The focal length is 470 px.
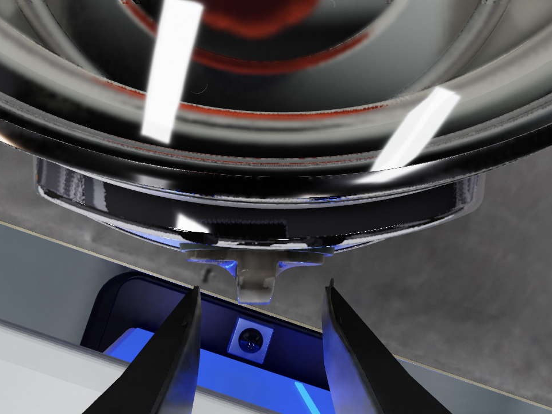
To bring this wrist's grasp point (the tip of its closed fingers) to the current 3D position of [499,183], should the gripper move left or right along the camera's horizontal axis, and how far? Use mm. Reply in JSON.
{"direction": "right", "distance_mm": 110}

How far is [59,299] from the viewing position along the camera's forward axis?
93.8 centimetres

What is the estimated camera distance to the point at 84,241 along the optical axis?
0.697 feet

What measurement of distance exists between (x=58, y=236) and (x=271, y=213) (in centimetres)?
15.1

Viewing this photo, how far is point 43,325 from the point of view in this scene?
3.065 feet

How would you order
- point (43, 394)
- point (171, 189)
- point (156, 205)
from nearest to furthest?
point (171, 189), point (156, 205), point (43, 394)

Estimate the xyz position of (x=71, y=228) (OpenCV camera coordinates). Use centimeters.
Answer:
(-9.5, 1.0, 21.2)

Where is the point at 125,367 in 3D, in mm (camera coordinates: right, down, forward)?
(-70, 75, 215)

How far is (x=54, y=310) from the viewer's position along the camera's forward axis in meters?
0.936

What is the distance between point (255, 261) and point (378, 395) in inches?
1.60

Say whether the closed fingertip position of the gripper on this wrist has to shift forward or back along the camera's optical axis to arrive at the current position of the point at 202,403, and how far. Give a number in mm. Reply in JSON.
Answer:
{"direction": "forward", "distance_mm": 83}

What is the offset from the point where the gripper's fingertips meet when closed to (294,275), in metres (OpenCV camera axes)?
(0.013, 0.006, 0.088)

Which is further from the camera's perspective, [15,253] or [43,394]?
[15,253]

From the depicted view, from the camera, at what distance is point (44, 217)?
211 millimetres

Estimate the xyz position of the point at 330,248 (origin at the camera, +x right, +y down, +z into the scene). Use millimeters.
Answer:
(14, 11, 125)

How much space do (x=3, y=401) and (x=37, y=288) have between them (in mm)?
820

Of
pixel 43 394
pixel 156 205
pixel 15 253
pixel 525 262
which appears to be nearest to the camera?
pixel 156 205

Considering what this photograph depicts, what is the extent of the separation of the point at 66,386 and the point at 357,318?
159 millimetres

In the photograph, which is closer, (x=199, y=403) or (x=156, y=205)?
(x=156, y=205)

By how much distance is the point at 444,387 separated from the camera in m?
0.993

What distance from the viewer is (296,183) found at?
0.251ft

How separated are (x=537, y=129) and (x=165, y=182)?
0.061 m

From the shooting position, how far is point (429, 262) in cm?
22.4

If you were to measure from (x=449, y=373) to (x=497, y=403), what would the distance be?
0.925 metres

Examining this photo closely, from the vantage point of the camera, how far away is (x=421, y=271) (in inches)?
8.82

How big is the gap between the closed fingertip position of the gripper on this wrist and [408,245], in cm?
11.4

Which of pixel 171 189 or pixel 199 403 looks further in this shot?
pixel 199 403
